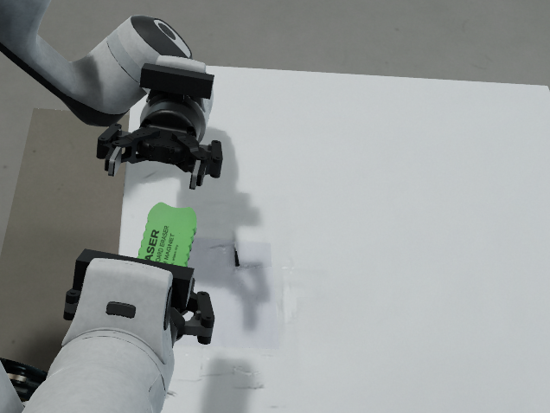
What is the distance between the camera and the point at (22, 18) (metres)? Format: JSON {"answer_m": 0.8}
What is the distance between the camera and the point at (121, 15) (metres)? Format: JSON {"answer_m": 2.4}
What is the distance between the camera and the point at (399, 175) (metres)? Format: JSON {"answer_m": 1.2}
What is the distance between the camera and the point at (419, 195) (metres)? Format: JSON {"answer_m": 1.2}
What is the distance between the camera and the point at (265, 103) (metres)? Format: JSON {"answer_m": 1.3}
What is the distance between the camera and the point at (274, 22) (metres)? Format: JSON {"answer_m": 2.5}
